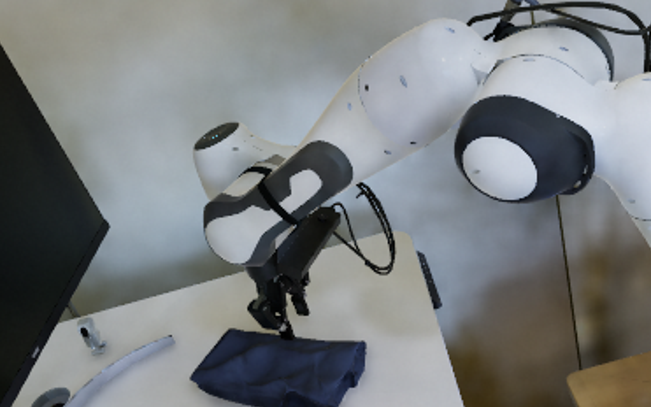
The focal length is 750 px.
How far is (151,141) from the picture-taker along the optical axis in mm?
1495

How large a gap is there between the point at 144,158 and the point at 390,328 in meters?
0.635

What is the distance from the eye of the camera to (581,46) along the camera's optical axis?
69.3 centimetres

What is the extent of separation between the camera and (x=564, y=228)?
5.490ft

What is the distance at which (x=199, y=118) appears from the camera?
1478mm

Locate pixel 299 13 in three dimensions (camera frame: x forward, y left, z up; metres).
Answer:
(1.386, 0.046, 0.347)

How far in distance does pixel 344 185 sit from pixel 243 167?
0.230m

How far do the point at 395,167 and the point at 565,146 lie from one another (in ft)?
3.091

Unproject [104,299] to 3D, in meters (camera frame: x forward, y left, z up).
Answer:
(1.680, 0.483, -0.210)

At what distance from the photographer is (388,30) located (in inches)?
55.65

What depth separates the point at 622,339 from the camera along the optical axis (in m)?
1.859

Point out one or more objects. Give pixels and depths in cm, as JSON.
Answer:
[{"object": "dark blue folded cloth", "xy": [246, 381], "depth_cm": 112.5}]

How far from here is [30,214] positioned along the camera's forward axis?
110.4 centimetres

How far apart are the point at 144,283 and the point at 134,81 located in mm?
467

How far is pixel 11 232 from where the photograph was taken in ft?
3.459
